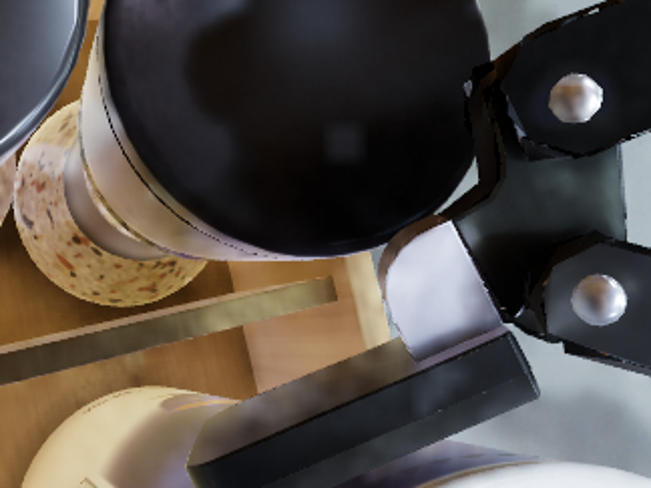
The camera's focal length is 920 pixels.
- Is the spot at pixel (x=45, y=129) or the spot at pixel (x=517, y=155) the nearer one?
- the spot at pixel (x=517, y=155)
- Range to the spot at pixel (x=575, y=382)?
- around 329 mm
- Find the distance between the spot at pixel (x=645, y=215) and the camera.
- around 349 mm
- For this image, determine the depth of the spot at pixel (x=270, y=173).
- around 124 mm
